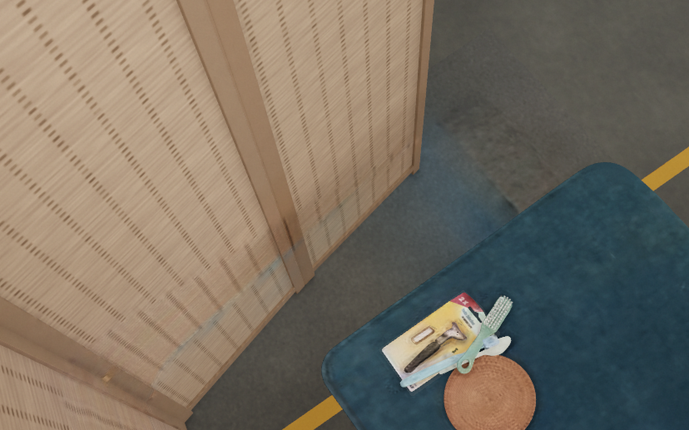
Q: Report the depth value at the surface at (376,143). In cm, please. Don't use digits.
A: Two hundred one centimetres.
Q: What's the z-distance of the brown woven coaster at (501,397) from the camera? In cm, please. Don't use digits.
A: One hundred forty-four centimetres.
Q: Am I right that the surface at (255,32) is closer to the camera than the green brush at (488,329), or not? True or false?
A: True.
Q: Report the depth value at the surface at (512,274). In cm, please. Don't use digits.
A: One hundred fifty-two centimetres.
